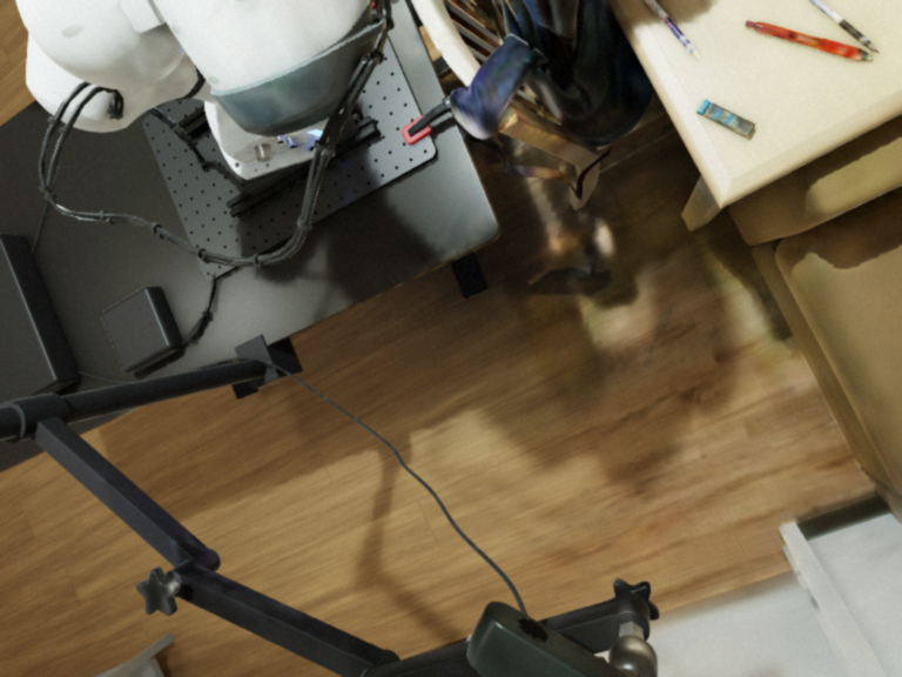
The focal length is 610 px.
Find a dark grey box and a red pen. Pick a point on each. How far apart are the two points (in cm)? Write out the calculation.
Dark grey box: pixel (141, 339), depth ~ 105.8 cm
Red pen: pixel (850, 52), depth ~ 74.2 cm
Offset in the image plane ~ 108.2 cm
Depth offset = 105.8 - 74.2 = 31.6 cm
Straight-line distance = sqrt(offset in the image plane**2 + depth offset**2) = sqrt(108.2**2 + 31.6**2) = 112.7 cm
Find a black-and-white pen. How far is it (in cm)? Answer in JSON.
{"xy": [839, 22], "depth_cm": 74.8}
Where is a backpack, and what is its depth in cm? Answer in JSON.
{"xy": [569, 54], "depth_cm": 80.4}
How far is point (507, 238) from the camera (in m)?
1.676
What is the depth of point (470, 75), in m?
0.806
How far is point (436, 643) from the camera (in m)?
1.843
